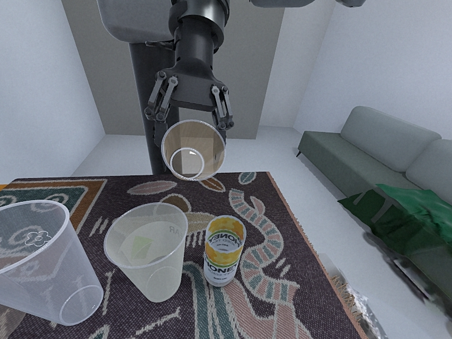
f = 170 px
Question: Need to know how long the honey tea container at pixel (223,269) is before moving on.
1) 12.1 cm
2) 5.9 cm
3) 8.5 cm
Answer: 1)

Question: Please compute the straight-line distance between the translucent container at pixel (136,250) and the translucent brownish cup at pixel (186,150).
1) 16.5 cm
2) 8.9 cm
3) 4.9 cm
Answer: 1)

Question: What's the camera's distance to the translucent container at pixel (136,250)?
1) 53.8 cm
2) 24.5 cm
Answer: 2)

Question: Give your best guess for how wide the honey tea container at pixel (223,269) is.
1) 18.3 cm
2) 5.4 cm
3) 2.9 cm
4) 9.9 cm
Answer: 2)

